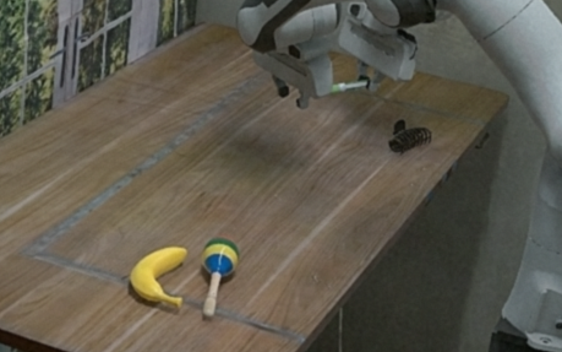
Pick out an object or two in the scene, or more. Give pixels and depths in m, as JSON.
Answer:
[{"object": "yellow banana", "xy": [141, 280], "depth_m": 2.220}, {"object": "colourful maraca", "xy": [225, 259], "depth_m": 2.293}]

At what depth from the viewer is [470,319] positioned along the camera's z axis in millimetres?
3496

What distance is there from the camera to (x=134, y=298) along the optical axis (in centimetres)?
222.8

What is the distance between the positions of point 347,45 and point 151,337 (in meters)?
0.984

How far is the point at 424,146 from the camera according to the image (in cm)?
293.0

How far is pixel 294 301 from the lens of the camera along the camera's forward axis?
2.283 metres

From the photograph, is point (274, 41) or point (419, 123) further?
point (419, 123)

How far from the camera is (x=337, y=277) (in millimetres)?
2372

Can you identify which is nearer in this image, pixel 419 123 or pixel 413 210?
pixel 413 210

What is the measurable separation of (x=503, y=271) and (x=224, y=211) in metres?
1.081

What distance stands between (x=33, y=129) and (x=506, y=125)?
1106 mm

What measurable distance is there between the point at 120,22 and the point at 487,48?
1.150 m

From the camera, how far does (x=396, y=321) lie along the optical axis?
3.570m

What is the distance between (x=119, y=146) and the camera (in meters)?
2.746

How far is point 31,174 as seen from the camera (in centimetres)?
258.5

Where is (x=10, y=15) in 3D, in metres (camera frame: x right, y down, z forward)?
(-0.481, -0.285, 2.622)

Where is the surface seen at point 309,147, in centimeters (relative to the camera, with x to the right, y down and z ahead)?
(5.4, -5.4, 285.3)
